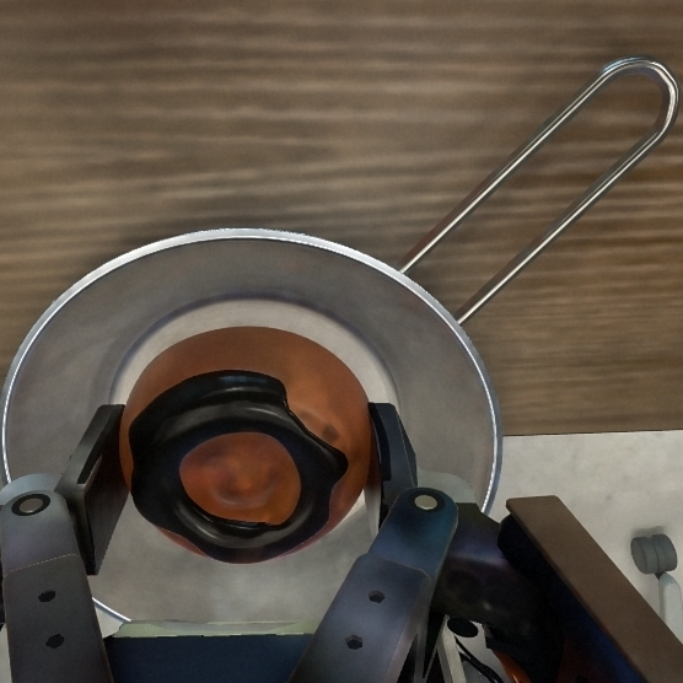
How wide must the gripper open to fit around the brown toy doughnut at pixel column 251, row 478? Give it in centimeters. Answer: 5.7 cm.
